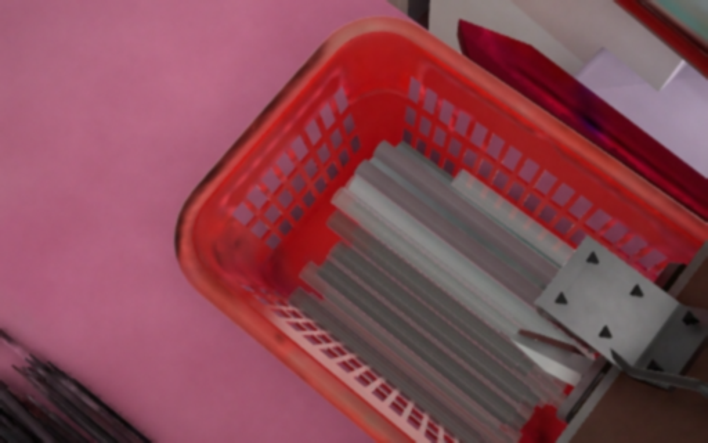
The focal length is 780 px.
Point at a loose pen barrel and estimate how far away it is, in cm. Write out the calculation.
Pixel: (405, 274)
Endpoints: (330, 216), (529, 370)
Span in pixels = √((529 - 330)² + (370 - 216)²) = 252 px
Actual span ≈ 11.5 cm
Distance = focal length · actual span / span in pixels = 780 · 11.5 / 252 = 35.6 cm
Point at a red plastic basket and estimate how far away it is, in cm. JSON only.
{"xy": [220, 256], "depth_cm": 33.6}
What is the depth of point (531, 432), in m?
0.37
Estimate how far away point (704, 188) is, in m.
0.41
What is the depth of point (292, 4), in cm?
44.2
